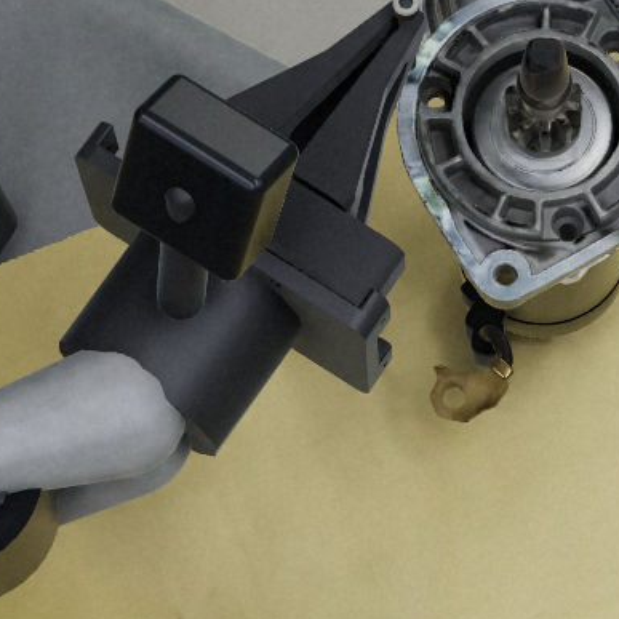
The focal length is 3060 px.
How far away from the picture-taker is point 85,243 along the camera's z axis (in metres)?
1.164

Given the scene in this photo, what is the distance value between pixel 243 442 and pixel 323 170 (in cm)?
27.1

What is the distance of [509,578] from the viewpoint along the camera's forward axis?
1118 millimetres

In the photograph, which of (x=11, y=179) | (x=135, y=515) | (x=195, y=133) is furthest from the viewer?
(x=11, y=179)

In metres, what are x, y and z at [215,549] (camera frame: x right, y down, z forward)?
(-0.035, 0.088, 1.129)

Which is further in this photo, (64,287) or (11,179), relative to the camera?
(11,179)

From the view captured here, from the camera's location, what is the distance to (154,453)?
87.7cm

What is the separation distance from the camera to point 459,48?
99.9 cm

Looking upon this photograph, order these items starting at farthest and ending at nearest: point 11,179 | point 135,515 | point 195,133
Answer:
point 11,179 > point 135,515 > point 195,133

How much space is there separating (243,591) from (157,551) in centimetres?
3.5

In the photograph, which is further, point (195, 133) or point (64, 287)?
point (64, 287)

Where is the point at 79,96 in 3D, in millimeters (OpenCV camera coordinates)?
(-130, -120, 1738)

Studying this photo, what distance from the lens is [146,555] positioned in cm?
113.0

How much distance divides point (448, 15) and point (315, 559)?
220mm

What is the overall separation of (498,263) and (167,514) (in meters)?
0.214

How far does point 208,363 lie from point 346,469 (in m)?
0.261

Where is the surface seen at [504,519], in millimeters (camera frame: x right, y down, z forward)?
(72, 77, 1124)

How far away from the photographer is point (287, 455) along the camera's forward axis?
113.6 centimetres

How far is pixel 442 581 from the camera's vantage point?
1.119 meters

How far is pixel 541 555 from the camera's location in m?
1.119

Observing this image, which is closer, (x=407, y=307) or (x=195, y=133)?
(x=195, y=133)

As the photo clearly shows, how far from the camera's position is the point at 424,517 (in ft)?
3.695

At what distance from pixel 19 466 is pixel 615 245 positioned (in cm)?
22.1
